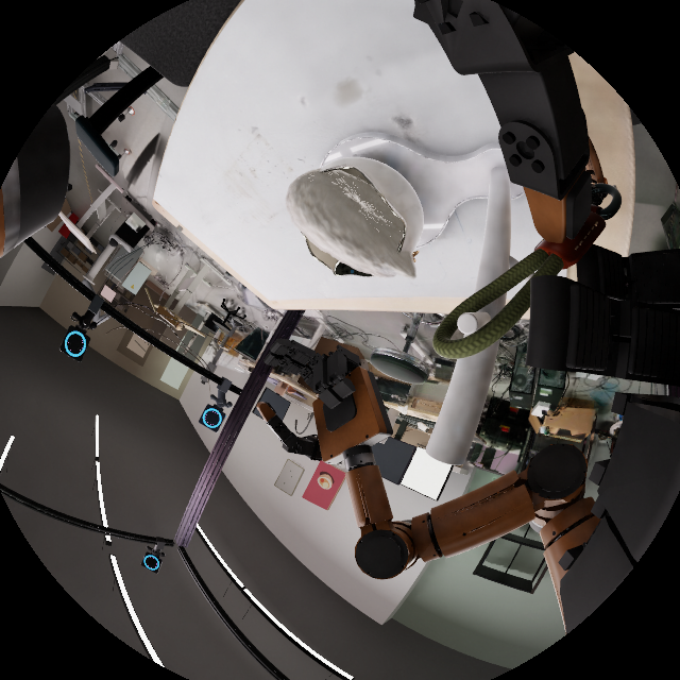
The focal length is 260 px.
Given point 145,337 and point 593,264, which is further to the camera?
point 145,337

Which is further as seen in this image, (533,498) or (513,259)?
(533,498)

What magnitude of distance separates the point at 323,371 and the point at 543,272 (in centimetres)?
34.4

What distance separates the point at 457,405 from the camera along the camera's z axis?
0.333 ft

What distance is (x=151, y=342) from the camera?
100.9 centimetres

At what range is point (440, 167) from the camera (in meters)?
0.200

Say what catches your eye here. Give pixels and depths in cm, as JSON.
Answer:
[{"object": "white furry round pouch", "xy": [361, 241], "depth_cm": 19.0}, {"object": "white eggshell-shaped bowl", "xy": [383, 183], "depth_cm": 18.7}, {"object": "keychain", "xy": [558, 254], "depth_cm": 6.9}]

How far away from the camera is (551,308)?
4.6cm

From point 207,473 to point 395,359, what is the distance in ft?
4.326

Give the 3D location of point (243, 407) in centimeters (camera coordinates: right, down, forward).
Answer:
(-58.4, 41.0, 144.7)

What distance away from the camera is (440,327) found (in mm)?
101

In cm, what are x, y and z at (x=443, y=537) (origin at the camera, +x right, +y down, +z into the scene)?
(13.4, 25.4, 24.3)

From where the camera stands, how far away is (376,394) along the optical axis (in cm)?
38.4

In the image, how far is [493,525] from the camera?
0.728 ft

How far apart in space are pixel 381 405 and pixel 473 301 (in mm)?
301

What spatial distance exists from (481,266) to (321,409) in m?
0.364

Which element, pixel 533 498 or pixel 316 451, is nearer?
pixel 533 498

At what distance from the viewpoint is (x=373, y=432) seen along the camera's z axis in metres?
0.335
